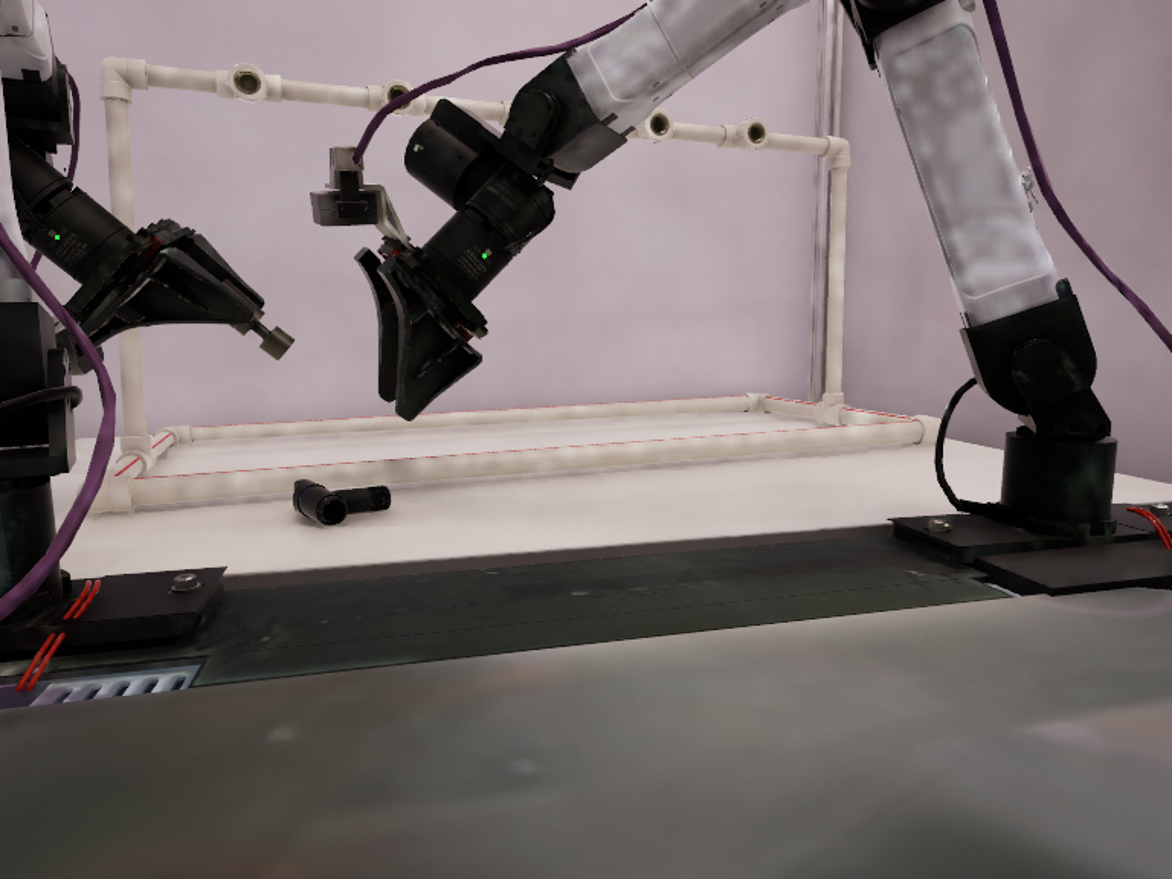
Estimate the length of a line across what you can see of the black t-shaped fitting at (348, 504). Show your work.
Physical size ~ 7.3 cm
Opposite edges: (293, 500), (389, 507)
Apparent size = sqrt((389 - 293)**2 + (507 - 500)**2) = 96 px
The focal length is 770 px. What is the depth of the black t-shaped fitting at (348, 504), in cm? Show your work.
Distance = focal length * physical size / apparent size = 770 * 7.3 / 96 = 58.6 cm
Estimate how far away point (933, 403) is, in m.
1.077
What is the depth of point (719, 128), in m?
0.974
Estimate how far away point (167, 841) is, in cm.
21.8
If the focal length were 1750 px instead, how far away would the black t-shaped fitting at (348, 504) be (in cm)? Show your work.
Distance = focal length * physical size / apparent size = 1750 * 7.3 / 96 = 133.1 cm
